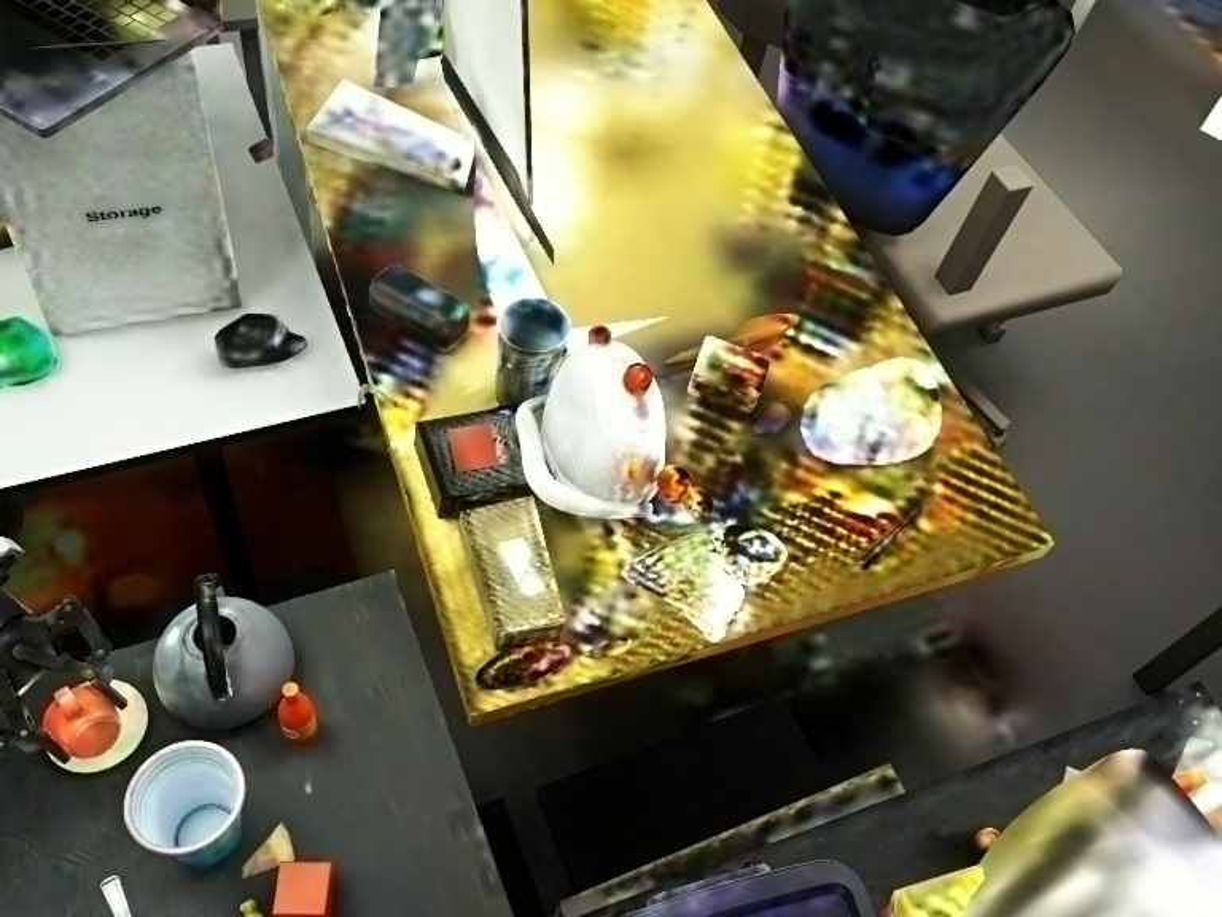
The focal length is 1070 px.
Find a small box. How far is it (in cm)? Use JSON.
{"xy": [516, 573], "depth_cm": 116.5}
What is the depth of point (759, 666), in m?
2.05
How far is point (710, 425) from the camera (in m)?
1.38
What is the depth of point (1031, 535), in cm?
135.1
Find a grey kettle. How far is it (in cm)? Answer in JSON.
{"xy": [239, 642], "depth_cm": 104.9}
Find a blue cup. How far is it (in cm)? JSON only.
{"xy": [164, 811], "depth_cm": 99.7}
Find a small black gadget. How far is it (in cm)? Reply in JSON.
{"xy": [236, 338], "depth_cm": 141.2}
